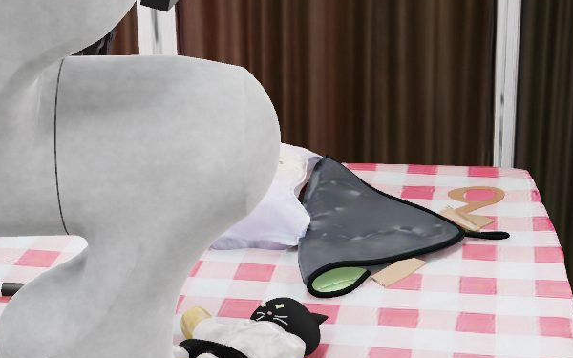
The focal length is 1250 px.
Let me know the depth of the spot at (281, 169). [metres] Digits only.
1.50
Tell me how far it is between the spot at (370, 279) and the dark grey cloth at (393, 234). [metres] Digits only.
0.09
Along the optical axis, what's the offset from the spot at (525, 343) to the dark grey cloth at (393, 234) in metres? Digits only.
0.20
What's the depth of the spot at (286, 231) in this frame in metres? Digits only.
1.43
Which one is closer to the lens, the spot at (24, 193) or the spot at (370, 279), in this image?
spot at (24, 193)
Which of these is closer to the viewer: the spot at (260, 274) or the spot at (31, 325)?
spot at (31, 325)
